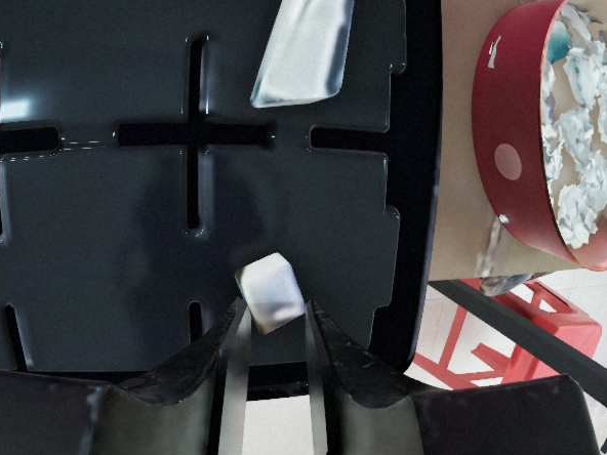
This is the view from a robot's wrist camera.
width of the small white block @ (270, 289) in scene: 1.9 centimetres
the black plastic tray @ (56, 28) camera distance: 11.5 centimetres
